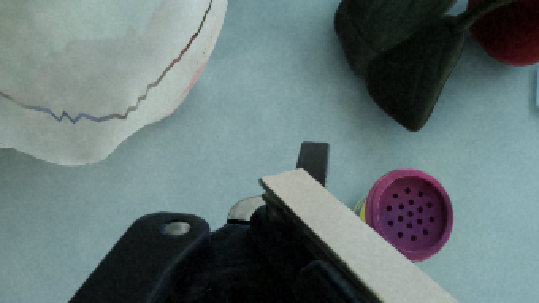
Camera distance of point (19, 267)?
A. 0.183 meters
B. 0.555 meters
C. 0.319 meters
C. 0.319 meters
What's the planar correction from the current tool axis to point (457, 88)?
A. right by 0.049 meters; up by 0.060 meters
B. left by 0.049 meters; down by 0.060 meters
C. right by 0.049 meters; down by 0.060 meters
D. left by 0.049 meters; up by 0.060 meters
C. right by 0.049 meters; down by 0.060 meters
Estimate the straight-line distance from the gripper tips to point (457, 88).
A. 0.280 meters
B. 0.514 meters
A. 0.280 meters
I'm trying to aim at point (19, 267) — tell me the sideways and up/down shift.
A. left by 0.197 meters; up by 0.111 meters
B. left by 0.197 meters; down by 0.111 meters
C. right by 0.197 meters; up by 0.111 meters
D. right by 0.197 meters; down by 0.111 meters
B. left by 0.197 meters; down by 0.111 meters
